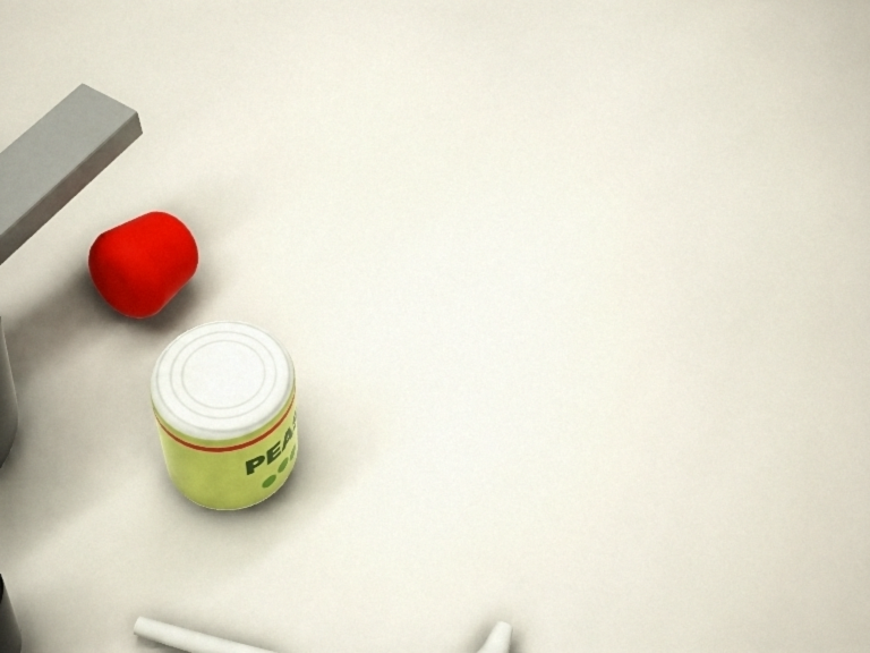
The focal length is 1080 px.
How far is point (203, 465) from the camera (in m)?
0.34
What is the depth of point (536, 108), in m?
0.50
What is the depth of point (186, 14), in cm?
51.7
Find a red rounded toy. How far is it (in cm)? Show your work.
Location: (130, 261)
Endpoints: (104, 298), (181, 221)
Size in pixels = √((181 - 104)² + (298 - 221)²) = 109 px
Physical size ≈ 4.0 cm
Distance = focal length × physical size / size in pixels = 1080 × 4.0 / 109 = 39.6 cm
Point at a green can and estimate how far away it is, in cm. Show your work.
Location: (244, 376)
Endpoints: (220, 320), (227, 510)
Size in pixels = √((227 - 220)² + (510 - 320)²) = 190 px
Physical size ≈ 6.4 cm
Distance = focal length × physical size / size in pixels = 1080 × 6.4 / 190 = 36.4 cm
